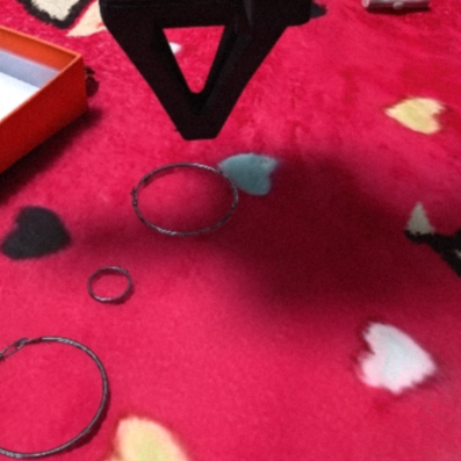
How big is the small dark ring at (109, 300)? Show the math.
Actual span ≈ 1.9 cm
Edge pixels: (87, 287), (132, 283)
Apparent span = √((132 − 87)² + (287 − 283)²) = 45 px
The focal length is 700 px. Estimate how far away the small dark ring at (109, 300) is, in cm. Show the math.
Distance = focal length × actual span / apparent span = 700 × 1.9 / 45 = 29.6 cm
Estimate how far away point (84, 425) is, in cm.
24.8
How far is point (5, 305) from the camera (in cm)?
28.5
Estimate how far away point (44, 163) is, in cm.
35.1
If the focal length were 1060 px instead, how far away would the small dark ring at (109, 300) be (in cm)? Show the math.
Distance = focal length × actual span / apparent span = 1060 × 1.9 / 45 = 44.8 cm
